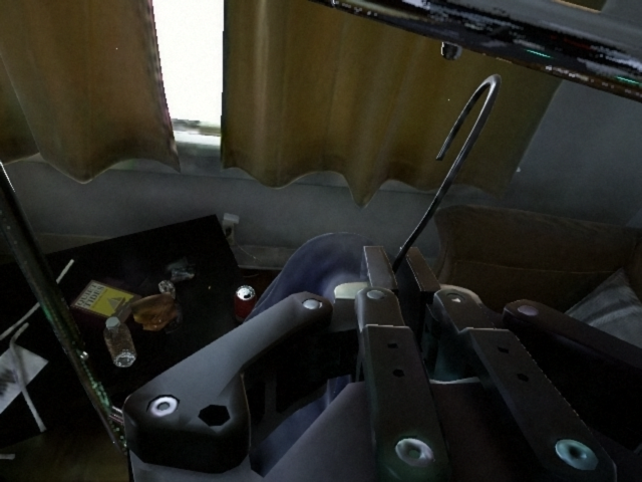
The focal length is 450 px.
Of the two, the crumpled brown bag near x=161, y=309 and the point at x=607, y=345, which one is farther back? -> the crumpled brown bag near x=161, y=309
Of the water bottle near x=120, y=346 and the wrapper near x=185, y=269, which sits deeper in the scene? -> the wrapper
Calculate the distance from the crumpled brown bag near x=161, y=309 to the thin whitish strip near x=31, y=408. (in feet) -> 1.3 feet
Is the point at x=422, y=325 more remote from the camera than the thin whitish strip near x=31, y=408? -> no
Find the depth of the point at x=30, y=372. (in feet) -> 4.0 feet
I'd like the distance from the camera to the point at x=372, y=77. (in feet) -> 4.1 feet
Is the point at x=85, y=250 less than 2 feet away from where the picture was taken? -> no
